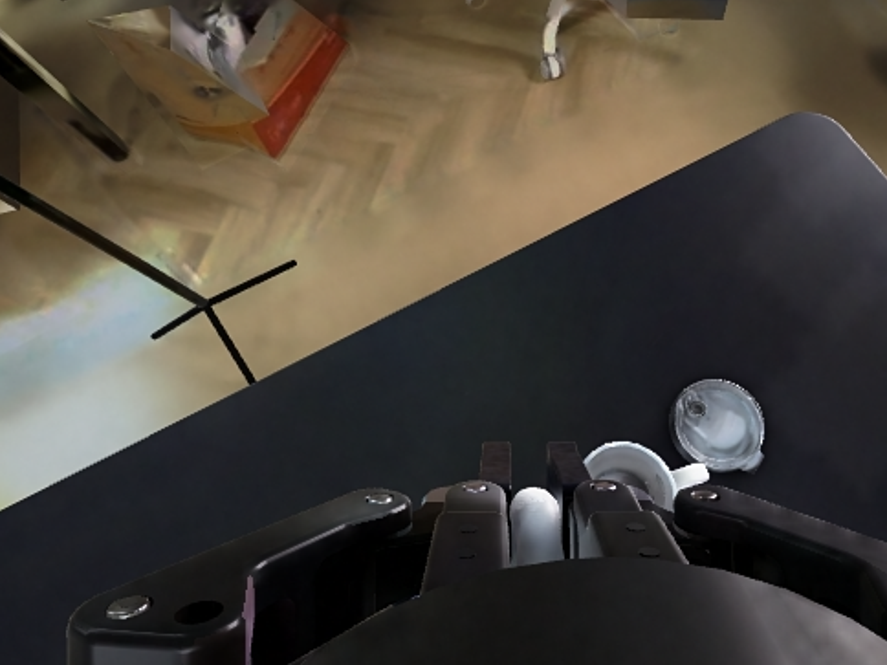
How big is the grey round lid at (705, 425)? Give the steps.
True span ≈ 9.4 cm
Opposite edges: (668, 425), (763, 425)
Span in the image = 763 - 668 = 95 px
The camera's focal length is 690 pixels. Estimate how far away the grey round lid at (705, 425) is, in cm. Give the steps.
Depth = focal length * true span / span in the image = 690 * 9.4 / 95 = 68.3 cm
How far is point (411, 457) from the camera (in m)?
0.74
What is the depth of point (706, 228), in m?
0.80
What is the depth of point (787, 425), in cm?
70.3
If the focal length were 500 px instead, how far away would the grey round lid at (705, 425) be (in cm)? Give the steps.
Depth = focal length * true span / span in the image = 500 * 9.4 / 95 = 49.5 cm
